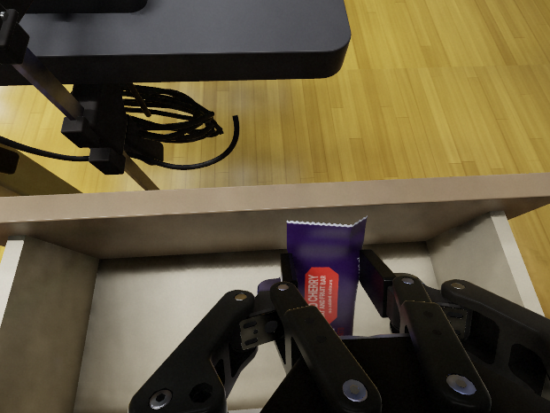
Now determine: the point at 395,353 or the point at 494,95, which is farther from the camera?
The point at 494,95

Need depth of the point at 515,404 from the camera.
About 66 mm

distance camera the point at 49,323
About 218 mm

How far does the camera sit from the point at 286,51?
About 194 mm

